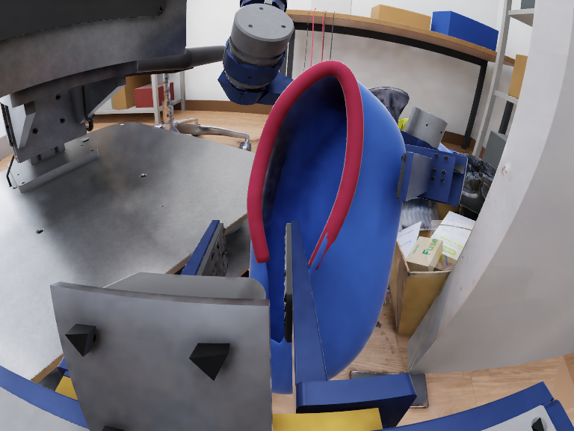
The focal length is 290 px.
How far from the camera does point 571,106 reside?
0.656 feet

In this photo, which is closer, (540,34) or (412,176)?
(412,176)

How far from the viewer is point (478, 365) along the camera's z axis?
1.611 ft

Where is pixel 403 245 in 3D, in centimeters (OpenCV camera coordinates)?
(28.5, 7.2, 66.6)

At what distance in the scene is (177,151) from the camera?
47.7 centimetres

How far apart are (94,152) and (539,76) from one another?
2.299ft

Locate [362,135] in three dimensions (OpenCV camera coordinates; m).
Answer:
(0.037, -0.039, 0.132)

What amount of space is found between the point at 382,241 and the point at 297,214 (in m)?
0.064

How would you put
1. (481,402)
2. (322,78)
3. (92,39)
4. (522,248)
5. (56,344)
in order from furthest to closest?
(481,402) > (522,248) > (92,39) > (56,344) > (322,78)

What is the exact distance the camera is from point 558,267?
1.059 feet

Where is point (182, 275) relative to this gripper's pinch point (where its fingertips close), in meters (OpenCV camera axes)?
(-0.001, -0.005, -0.098)

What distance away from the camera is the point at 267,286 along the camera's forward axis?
161 millimetres

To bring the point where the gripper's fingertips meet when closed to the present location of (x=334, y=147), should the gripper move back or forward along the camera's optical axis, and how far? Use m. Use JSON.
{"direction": "forward", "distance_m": 0.052}

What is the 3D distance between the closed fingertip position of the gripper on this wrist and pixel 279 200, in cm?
5.7

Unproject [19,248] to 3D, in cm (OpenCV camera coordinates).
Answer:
(-31.9, 4.0, 23.7)

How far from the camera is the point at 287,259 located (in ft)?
0.353

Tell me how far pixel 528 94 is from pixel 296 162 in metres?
0.335

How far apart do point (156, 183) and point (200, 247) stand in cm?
30.9

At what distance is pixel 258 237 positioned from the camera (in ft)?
0.502

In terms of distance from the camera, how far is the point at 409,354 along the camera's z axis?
54.5 centimetres

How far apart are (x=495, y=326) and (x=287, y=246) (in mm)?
523

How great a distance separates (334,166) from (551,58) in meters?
0.315

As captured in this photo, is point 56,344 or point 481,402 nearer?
point 56,344

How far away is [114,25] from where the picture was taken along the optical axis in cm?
21.5

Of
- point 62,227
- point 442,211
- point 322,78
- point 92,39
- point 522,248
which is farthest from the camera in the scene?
point 442,211

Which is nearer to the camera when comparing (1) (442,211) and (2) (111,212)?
(2) (111,212)

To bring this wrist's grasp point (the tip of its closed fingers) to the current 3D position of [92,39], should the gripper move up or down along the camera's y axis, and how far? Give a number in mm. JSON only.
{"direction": "up", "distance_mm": 189}
